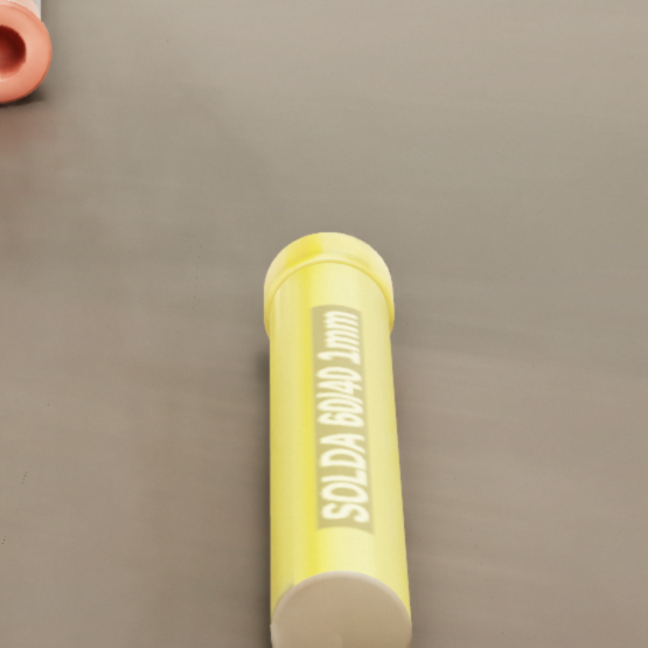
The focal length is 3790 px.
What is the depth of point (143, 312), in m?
0.50
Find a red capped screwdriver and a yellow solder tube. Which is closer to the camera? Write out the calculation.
Red capped screwdriver: pixel (5, 49), depth: about 58.1 cm
Yellow solder tube: pixel (334, 556), depth: about 39.2 cm
Comparison: 39.2 < 58.1
Closer: yellow solder tube
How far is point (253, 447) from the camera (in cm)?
45.5
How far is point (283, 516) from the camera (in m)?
0.41
